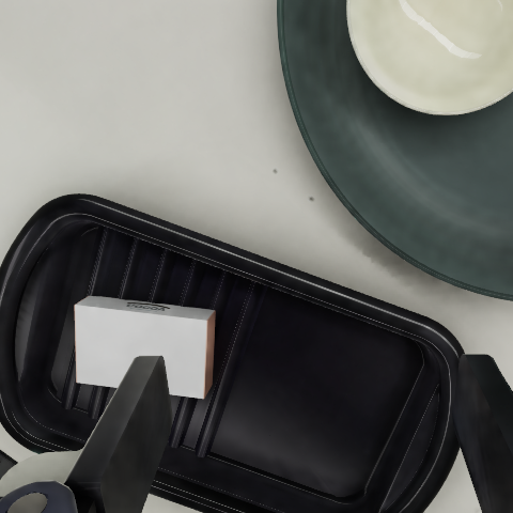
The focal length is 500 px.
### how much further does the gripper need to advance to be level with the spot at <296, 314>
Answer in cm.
13.9 centimetres along the approach axis.

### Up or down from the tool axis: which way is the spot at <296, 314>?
Go down.

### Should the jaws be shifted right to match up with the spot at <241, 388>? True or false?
False.

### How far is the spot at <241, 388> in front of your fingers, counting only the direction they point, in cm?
13.5 centimetres along the approach axis.

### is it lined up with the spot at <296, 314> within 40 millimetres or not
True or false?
False.

